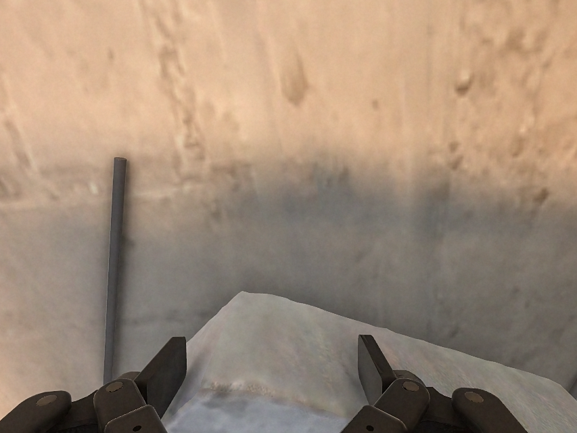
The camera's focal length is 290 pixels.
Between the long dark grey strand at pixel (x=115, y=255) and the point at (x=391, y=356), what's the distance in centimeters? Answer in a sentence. The segment joining the long dark grey strand at pixel (x=115, y=255) and the point at (x=391, y=356) has a length of 19.0 cm.
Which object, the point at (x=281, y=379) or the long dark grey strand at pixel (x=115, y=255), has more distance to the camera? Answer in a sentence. Of the two, the point at (x=281, y=379) and the long dark grey strand at pixel (x=115, y=255), the farther is the long dark grey strand at pixel (x=115, y=255).
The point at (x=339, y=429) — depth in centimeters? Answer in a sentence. In camera coordinates, the point at (x=339, y=429) has a depth of 12.0 cm.
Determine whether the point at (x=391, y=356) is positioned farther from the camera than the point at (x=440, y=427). Yes
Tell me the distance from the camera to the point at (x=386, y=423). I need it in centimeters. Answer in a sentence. The point at (x=386, y=423) has a depth from the camera of 7.6 cm.
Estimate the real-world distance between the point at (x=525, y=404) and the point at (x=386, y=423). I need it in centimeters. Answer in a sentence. The distance from the point at (x=525, y=404) to the point at (x=386, y=423) is 14.8 cm.
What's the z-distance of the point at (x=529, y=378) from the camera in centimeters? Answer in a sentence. From the lens, the point at (x=529, y=378) is about 18.9 cm away.
